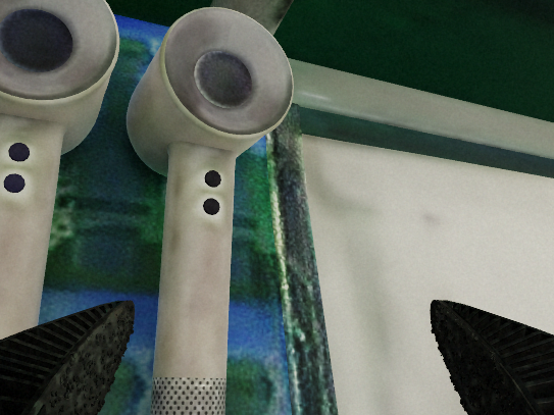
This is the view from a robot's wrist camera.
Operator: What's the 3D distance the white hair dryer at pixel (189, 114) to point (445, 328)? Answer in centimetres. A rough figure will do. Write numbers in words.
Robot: eighteen centimetres
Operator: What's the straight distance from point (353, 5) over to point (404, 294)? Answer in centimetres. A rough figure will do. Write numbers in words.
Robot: thirty-one centimetres
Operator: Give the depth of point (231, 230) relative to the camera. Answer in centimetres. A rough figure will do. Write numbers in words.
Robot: thirty-three centimetres
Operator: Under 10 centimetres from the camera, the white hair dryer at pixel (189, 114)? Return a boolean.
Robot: false
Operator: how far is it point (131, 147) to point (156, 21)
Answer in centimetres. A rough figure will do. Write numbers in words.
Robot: thirteen centimetres
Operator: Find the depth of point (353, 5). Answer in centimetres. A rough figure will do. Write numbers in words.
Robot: sixty centimetres
